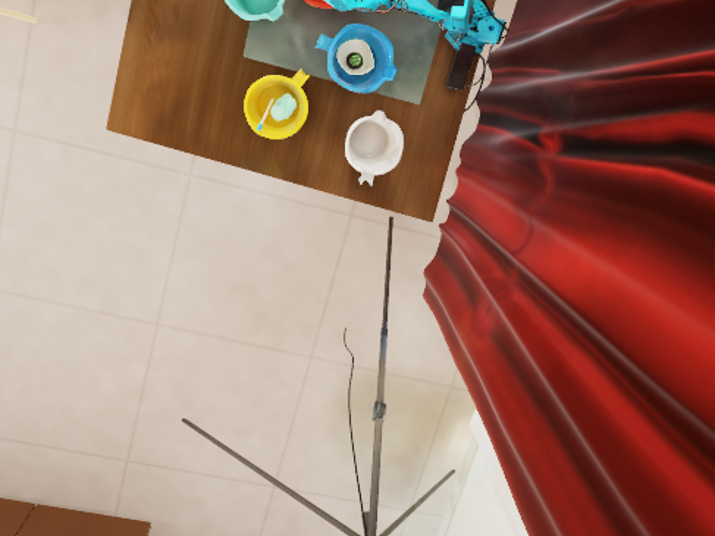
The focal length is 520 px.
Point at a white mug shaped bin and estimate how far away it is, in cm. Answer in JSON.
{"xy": [370, 149], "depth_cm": 117.1}
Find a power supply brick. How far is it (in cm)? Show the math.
Location: (454, 75)
Edge pixels: (454, 87), (467, 44)
Apparent size = √((467 − 454)² + (87 − 44)²) = 45 px
Physical size ≈ 9.5 cm
Distance = focal length × physical size / apparent size = 520 × 9.5 / 45 = 109.8 cm
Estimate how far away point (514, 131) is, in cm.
155.2
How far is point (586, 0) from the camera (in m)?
1.330
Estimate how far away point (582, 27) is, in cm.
125.7
